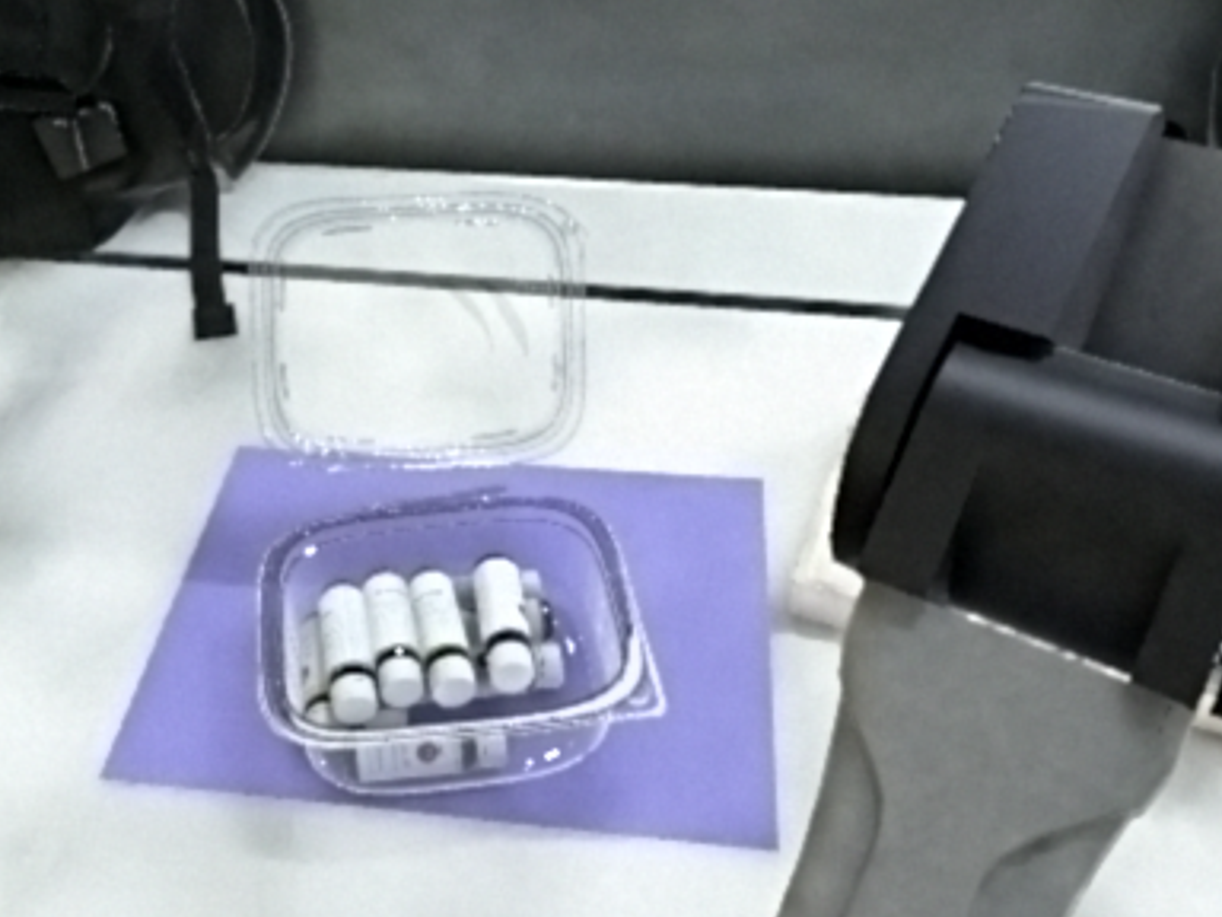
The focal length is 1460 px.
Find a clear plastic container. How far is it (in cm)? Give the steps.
Position in the image: (345, 294)
Endpoints: (252, 331), (584, 331)
Apparent size = 584 − 252 = 332 px
Real size ≈ 18.0 cm
Depth = focal length × real size / apparent size = 1460 × 18.0 / 332 = 79.2 cm
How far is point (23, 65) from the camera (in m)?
1.024
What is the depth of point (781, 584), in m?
0.798
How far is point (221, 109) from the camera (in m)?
1.242
